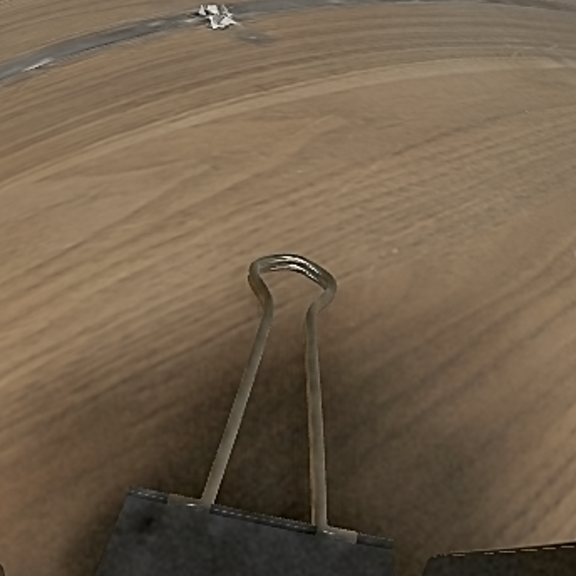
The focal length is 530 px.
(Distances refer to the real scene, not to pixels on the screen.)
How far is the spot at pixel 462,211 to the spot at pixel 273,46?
114mm
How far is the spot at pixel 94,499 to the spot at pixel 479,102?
225mm
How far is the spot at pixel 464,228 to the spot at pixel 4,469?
148mm
